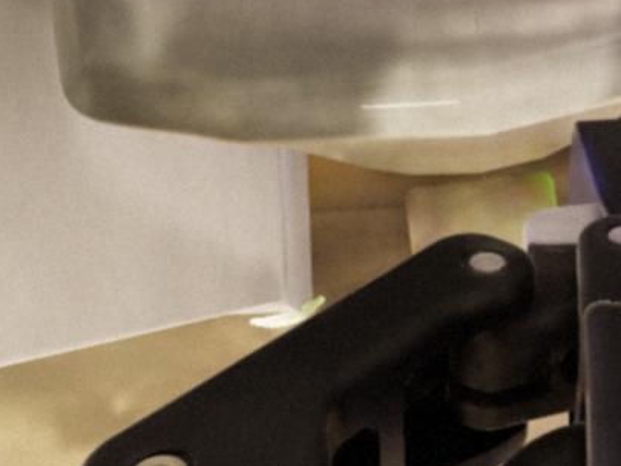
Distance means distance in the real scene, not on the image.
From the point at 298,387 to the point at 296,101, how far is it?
0.172m

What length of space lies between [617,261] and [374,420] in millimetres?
35

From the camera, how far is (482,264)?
0.388ft

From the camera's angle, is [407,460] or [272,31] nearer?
[407,460]

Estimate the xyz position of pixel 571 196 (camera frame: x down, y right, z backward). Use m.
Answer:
(-0.006, 0.044, -0.166)

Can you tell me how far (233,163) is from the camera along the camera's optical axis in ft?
2.166

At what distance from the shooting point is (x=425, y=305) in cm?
11.2

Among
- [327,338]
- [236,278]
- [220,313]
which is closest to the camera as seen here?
[327,338]

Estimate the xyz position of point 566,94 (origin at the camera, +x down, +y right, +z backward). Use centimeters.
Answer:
(-3.7, 6.8, -26.0)

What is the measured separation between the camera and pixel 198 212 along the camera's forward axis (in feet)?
1.881

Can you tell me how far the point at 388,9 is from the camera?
256 mm

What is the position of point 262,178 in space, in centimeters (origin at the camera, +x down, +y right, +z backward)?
(-4.1, -3.5, -74.8)

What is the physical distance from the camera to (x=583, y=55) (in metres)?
0.251

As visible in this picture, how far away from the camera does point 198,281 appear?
56.8cm

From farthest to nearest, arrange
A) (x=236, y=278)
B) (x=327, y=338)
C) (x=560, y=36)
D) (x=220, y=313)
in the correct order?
(x=236, y=278) → (x=220, y=313) → (x=560, y=36) → (x=327, y=338)

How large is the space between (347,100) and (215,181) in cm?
35.5

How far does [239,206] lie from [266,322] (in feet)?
0.638

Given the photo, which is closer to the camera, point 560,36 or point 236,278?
point 560,36

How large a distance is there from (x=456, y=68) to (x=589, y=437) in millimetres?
178

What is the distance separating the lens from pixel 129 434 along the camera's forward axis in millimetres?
96

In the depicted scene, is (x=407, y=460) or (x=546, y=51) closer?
(x=407, y=460)

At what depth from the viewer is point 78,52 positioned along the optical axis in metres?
0.273

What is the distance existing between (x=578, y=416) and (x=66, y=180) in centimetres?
31.6
